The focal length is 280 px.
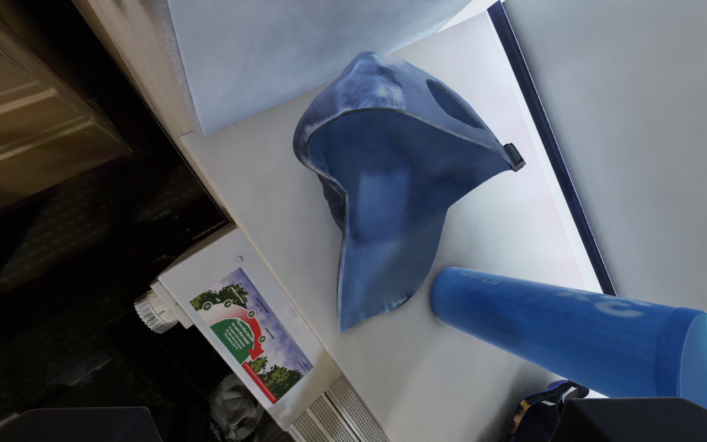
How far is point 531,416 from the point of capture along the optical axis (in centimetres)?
39.6

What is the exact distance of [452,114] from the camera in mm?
278

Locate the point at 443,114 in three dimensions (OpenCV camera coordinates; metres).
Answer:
(0.051, -0.061, 0.160)

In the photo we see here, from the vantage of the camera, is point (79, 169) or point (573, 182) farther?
point (79, 169)

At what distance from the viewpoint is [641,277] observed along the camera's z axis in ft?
1.284

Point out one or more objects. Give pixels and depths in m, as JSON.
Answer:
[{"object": "blue tube", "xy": [591, 350], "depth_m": 0.195}, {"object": "ribbed knob", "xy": [155, 321], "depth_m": 0.371}]

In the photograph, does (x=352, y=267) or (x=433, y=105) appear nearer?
(x=433, y=105)

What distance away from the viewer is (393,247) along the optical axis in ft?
0.999

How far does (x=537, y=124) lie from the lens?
35.9cm

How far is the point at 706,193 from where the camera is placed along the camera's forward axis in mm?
289

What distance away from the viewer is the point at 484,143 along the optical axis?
166mm

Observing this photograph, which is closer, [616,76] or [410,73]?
[410,73]

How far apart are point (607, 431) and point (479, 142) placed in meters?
0.152

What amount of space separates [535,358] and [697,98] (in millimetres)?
276

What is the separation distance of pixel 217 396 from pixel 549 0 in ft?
3.901

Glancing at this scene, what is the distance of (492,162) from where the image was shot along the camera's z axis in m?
0.284

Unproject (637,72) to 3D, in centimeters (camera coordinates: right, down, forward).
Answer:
(27.5, -14.3, 27.0)

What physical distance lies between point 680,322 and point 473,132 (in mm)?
171
